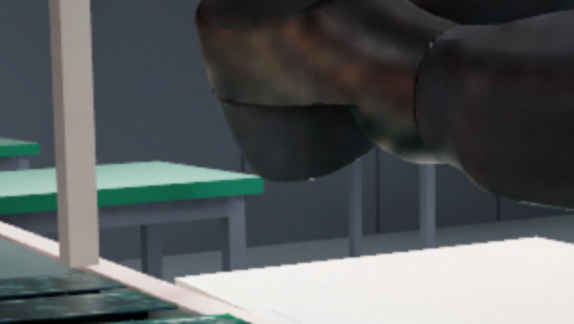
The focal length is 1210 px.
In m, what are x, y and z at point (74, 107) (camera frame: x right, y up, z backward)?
(-0.240, 0.062, -1.353)

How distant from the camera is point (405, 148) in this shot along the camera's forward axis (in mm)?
619

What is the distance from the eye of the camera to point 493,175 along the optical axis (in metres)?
0.56

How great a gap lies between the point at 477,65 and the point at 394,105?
0.06 metres

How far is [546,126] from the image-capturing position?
535 millimetres

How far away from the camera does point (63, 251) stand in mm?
1378

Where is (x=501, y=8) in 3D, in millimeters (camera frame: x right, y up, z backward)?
(115, 83, -668)

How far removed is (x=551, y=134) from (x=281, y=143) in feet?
0.59

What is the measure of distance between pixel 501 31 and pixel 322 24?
0.09m

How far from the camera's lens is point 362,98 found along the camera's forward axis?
0.61 m

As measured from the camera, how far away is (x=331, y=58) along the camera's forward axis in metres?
0.62

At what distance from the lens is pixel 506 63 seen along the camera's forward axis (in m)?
0.55

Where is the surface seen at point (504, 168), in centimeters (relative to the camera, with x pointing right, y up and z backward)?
(9.8, -0.3, -55.8)

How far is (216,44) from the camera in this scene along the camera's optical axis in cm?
65.4

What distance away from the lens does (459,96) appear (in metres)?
0.56
